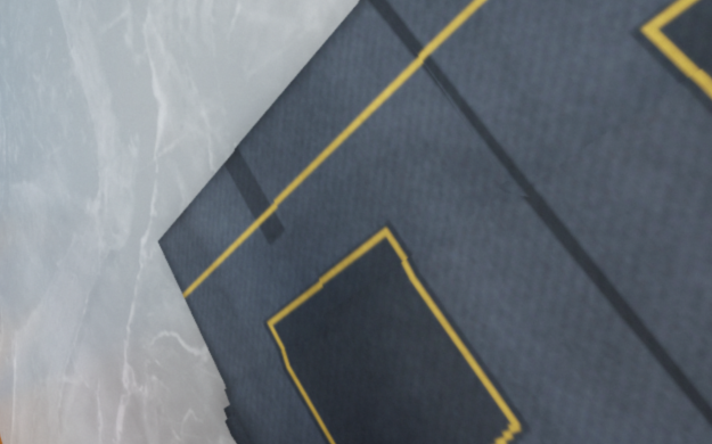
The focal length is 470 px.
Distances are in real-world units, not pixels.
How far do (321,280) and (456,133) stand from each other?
64 mm

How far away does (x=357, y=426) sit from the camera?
0.513 feet

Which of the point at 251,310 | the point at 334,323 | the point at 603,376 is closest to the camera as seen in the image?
the point at 603,376

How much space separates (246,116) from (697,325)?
14.6cm

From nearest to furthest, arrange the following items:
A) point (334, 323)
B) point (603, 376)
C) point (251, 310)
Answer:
1. point (603, 376)
2. point (334, 323)
3. point (251, 310)

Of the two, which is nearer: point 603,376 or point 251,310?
point 603,376

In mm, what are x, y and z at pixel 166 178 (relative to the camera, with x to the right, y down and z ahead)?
(-87, -20, 202)

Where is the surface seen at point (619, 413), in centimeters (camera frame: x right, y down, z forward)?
(6.0, 4.5, 12.1)

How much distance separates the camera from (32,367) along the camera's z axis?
28.8 cm

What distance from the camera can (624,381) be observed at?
0.120 m

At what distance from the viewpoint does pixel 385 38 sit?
0.461 feet

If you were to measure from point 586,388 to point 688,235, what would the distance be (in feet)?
0.140

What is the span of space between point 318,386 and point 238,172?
0.273 feet

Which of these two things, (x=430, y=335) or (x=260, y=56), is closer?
(x=430, y=335)

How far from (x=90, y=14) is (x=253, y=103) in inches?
4.46

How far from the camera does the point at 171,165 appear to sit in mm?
199

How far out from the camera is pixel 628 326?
0.386 feet

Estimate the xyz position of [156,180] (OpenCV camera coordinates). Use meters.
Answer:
(-0.094, -0.020, 0.205)

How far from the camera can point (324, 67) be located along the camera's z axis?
0.499 ft

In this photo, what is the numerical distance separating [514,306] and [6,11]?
1.016 ft

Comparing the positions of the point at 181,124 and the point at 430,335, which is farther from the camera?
the point at 181,124

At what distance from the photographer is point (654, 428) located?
118 mm

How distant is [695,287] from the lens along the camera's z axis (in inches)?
4.37
